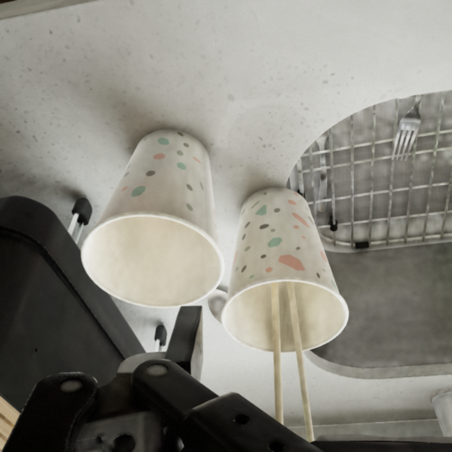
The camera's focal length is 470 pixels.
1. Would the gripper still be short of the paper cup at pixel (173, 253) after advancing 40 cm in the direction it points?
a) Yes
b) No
b) No
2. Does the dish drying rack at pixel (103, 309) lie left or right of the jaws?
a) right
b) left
b) left
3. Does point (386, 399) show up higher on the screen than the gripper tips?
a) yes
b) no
b) no
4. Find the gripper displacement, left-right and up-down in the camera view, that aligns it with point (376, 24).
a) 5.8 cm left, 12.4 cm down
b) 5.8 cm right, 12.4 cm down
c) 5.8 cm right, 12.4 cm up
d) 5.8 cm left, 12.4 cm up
c) 5.8 cm right, 12.4 cm up
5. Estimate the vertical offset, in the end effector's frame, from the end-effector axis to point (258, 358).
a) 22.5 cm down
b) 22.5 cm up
a) 22.5 cm down
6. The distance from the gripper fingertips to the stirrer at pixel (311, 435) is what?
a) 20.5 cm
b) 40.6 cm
a) 20.5 cm
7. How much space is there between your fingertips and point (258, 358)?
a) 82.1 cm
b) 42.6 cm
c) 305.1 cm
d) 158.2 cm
b) 42.6 cm
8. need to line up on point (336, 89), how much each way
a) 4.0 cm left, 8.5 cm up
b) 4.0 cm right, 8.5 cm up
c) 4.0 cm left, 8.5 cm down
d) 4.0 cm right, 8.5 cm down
b) 4.0 cm right, 8.5 cm up
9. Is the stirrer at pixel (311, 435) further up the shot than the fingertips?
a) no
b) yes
a) no
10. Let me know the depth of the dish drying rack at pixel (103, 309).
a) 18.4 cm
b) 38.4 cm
b) 38.4 cm
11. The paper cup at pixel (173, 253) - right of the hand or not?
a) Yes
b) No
b) No
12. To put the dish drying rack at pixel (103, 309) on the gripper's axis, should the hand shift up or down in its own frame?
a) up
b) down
b) down
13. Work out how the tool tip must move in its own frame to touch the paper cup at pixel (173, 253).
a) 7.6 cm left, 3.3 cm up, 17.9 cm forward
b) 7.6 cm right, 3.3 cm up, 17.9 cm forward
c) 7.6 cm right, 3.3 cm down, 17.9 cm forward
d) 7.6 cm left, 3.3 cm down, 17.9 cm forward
d) 7.6 cm left, 3.3 cm down, 17.9 cm forward
